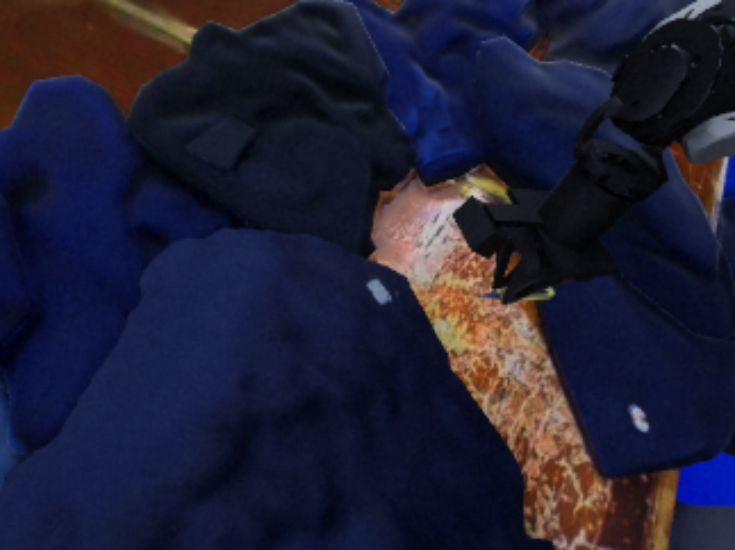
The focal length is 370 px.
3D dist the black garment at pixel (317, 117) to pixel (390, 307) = 34.1 centimeters.
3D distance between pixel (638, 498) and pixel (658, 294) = 28.7 centimeters.
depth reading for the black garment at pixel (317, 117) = 59.1 centimeters.
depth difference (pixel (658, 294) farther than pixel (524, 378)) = 8.4 centimeters.
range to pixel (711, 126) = 22.7 centimeters.
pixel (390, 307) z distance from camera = 41.5 centimeters.
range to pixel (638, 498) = 36.9 centimeters.
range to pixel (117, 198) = 42.3 centimeters.
